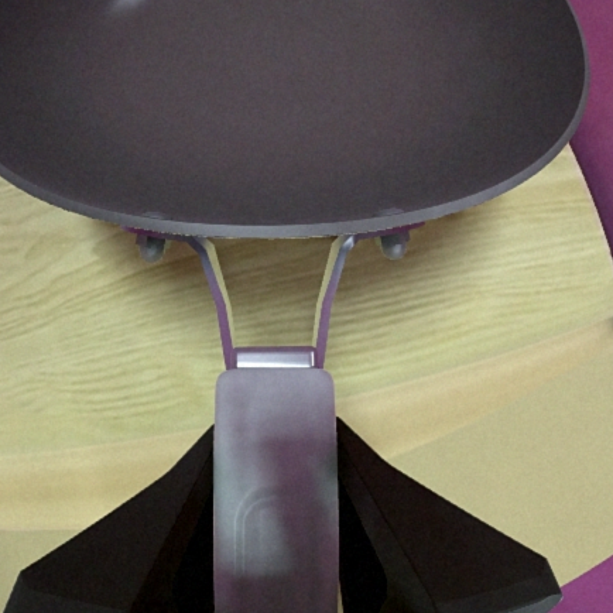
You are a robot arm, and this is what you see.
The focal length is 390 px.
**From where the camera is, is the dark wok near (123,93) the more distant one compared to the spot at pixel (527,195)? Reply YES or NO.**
NO

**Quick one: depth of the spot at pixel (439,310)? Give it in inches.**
Looks like 10.0 in.

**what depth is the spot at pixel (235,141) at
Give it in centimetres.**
Somewhere near 19.7 cm.

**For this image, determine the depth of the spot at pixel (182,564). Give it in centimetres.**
Approximately 8.1 cm.

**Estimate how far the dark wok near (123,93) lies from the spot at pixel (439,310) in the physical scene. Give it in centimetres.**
Around 24.1 cm.

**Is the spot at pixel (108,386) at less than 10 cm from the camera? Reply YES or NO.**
NO

